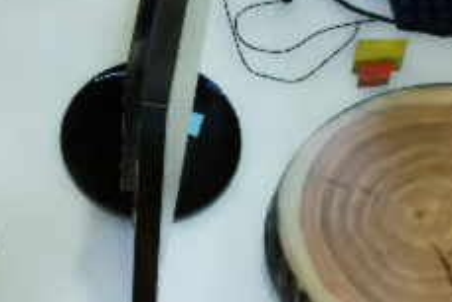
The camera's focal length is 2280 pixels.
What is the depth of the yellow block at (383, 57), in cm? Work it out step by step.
Real span ≈ 5.4 cm
Endpoints: (353, 57), (402, 57)
Apparent span = 402 − 353 = 49 px
Depth = focal length × real span ÷ apparent span = 2280 × 5.4 ÷ 49 = 251.3 cm
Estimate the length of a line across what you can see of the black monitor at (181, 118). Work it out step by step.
Real span ≈ 18.1 cm
Endpoints: (94, 76), (242, 148)
Apparent span = √((242 − 94)² + (148 − 76)²) = 165 px
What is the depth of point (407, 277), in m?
2.264
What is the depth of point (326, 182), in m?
2.333
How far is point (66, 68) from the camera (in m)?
2.479
